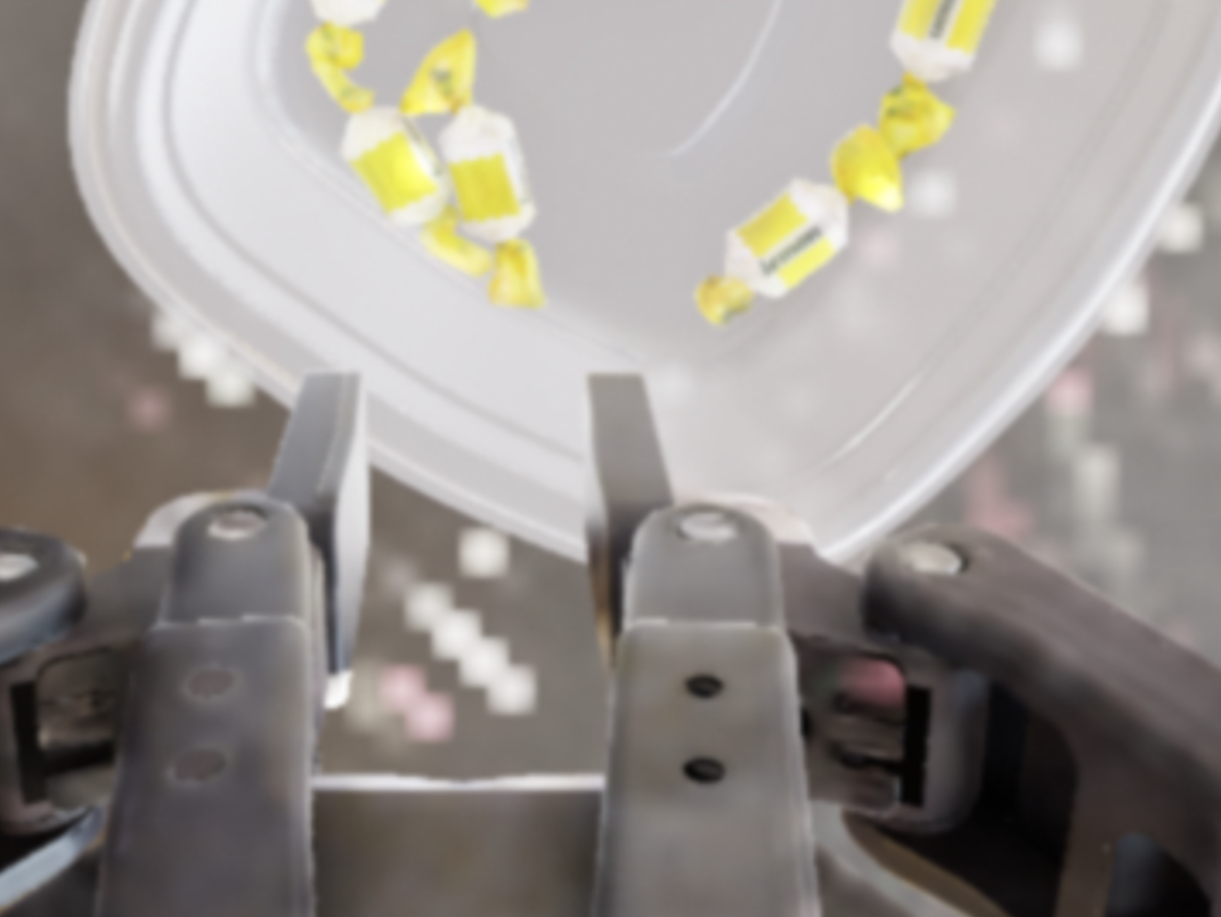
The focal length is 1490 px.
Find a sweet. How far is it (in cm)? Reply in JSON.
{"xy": [483, 203], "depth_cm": 29.0}
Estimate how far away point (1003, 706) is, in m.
0.127
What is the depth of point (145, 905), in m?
0.078
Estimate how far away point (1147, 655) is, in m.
0.108
